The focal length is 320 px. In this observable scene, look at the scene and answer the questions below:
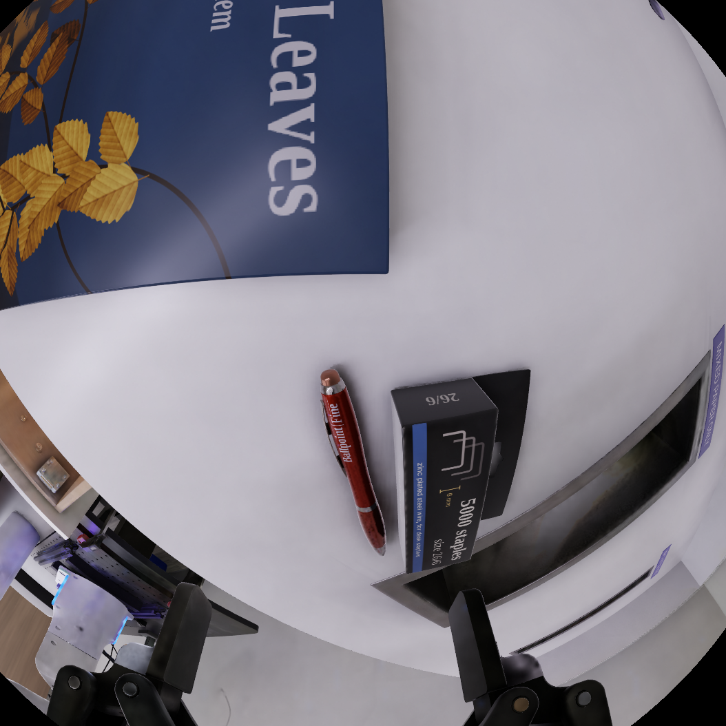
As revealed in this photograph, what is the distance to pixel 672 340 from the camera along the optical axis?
0.154m

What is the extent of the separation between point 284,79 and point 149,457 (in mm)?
192

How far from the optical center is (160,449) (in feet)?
0.500

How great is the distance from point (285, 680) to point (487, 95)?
141.7 centimetres

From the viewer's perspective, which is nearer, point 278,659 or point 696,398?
point 696,398

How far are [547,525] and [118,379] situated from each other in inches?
16.22

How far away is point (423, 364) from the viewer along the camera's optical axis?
14.4 centimetres

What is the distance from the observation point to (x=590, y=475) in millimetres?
189

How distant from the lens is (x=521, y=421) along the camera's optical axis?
0.513 feet

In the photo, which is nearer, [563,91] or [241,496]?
[563,91]

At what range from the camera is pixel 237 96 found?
6.0cm

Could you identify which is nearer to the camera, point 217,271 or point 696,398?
point 217,271

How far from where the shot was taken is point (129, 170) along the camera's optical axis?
6.4 cm

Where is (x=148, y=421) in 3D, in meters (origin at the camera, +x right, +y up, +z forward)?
(-0.114, -0.033, 0.145)

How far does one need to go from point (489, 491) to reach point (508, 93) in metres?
0.211

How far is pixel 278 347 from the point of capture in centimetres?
13.5

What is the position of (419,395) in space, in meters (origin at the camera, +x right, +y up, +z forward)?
(0.024, -0.014, 0.138)
